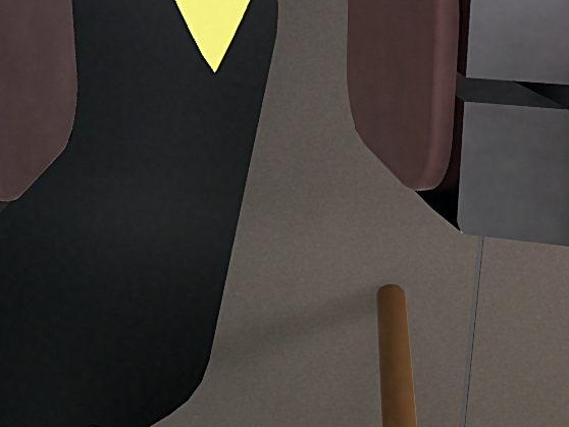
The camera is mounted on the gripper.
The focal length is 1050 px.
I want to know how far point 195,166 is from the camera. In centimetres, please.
Estimated at 67.5 centimetres.

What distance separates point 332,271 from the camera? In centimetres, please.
It's 100.1 centimetres away.

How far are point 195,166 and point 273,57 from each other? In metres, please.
Roughly 0.266 metres.

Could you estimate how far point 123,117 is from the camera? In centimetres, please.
About 65.8 centimetres from the camera.

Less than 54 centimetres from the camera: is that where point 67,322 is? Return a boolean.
False

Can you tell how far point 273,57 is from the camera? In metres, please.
It's roughly 0.914 metres from the lens.

